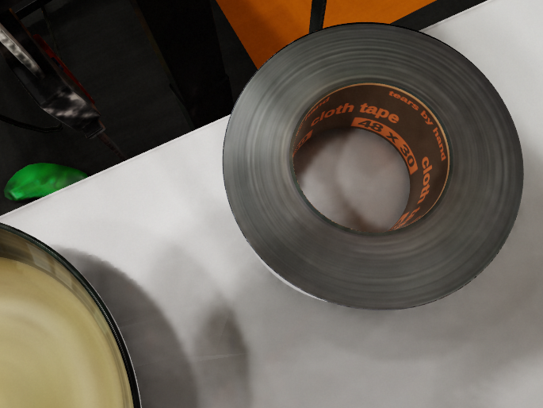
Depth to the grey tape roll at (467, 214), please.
16.2 cm

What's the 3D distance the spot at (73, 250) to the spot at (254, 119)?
13.8 cm

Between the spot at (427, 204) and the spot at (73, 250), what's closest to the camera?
the spot at (427, 204)

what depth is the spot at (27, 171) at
94.5 cm

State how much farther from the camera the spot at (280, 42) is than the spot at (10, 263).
89.8 cm

